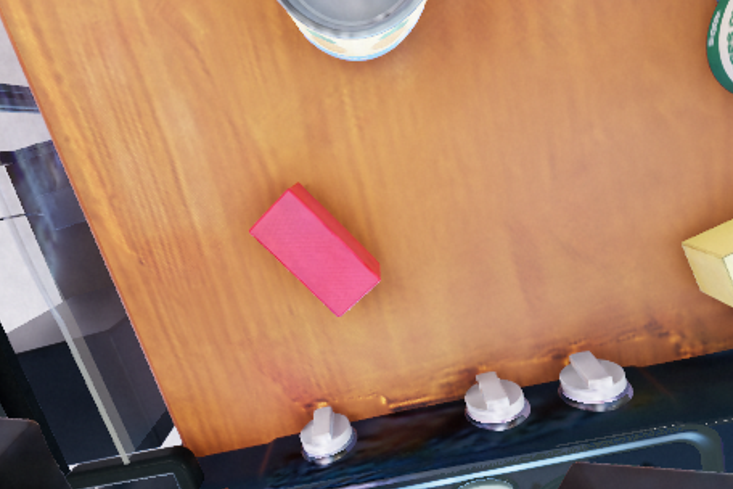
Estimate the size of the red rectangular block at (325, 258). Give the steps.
Physical span ≈ 6.1 cm
Edges: (271, 205), (363, 296)
Apparent span = √((363 − 271)² + (296 − 205)²) = 129 px
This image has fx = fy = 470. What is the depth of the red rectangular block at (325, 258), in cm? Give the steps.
Distance from the camera = focal length × physical span / apparent span = 470 × 6.1 / 129 = 22.2 cm
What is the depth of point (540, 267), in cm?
24.2
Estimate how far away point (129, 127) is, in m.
0.244
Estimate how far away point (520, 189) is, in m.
0.232
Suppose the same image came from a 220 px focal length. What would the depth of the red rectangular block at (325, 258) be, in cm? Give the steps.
Distance from the camera = focal length × physical span / apparent span = 220 × 6.1 / 129 = 10.4 cm
